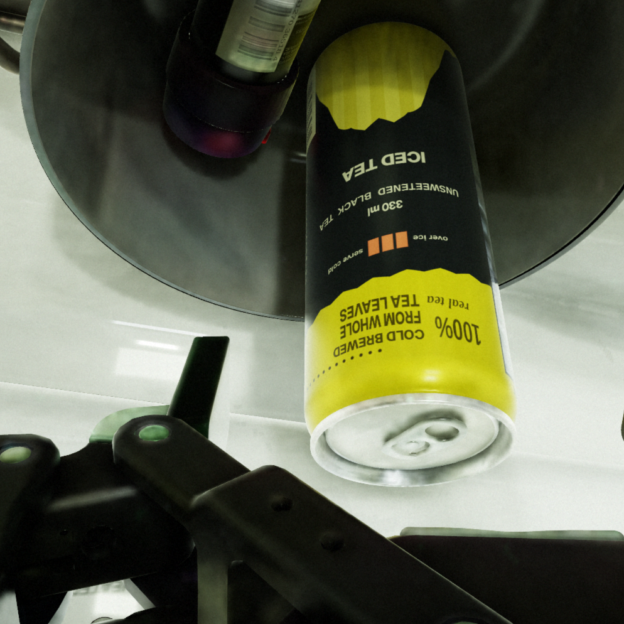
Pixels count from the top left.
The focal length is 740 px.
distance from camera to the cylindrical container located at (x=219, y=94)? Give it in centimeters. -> 23.2 cm
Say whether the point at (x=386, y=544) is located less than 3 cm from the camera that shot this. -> No
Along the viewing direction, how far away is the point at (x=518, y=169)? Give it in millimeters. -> 261 mm
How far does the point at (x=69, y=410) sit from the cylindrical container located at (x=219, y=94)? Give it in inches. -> 4.2 in
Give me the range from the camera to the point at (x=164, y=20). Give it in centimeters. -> 25.6 cm
